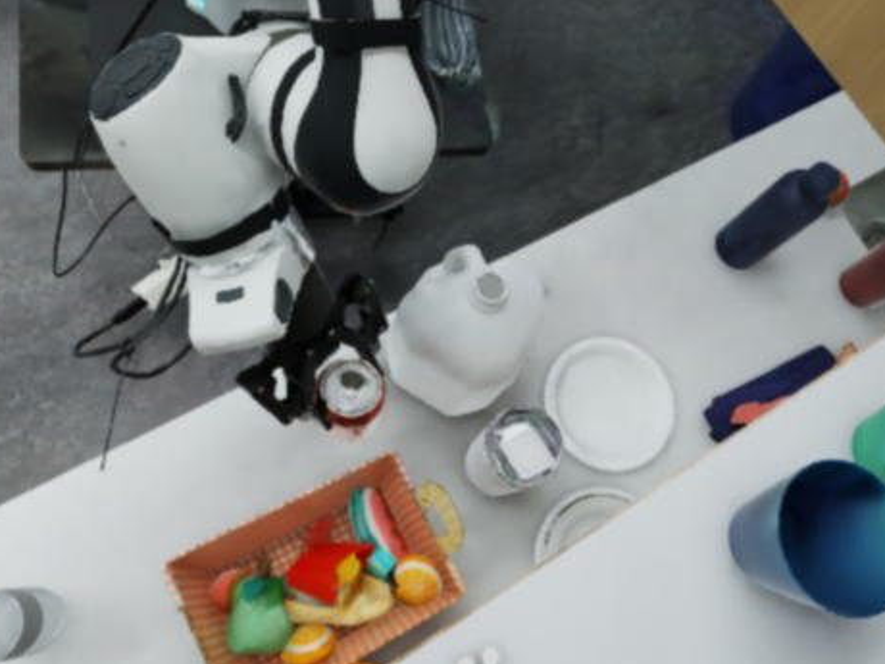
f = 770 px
- The white plastic gallon jug — depth? Tell me briefly.
- 78.6 centimeters from the camera.
- What is the width of the white plastic gallon jug? Tell me briefly.
- That'd be about 14.4 centimeters.
- Which one's further back, the plush watermelon slice or the clear bottle at (2, 616)? Tell me briefly.
- The plush watermelon slice is the farther one.
- Which is the far one, the red soda can at (339, 393) or the dark blue water bottle at (776, 228)? Tell me briefly.
- The dark blue water bottle is further away.
